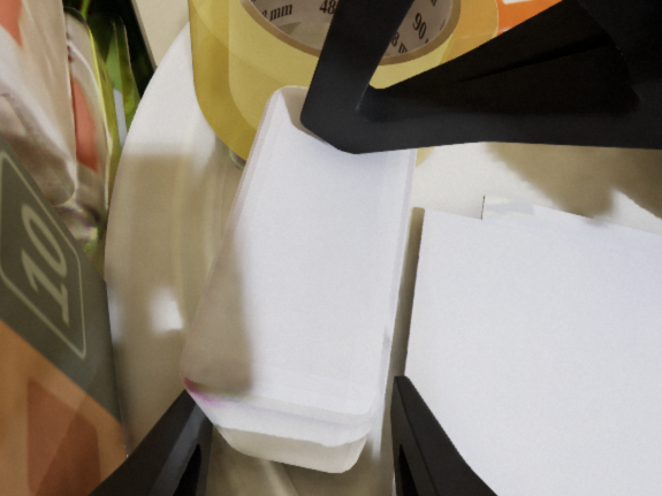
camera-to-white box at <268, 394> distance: 0.094 metres
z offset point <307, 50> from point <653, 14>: 0.095 metres
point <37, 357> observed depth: 0.102 metres
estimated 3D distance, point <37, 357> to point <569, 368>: 0.143 metres
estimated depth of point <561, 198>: 0.206 metres
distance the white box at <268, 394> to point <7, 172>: 0.072 metres
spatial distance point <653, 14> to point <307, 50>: 0.111 metres
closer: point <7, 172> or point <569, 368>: Point <7, 172>
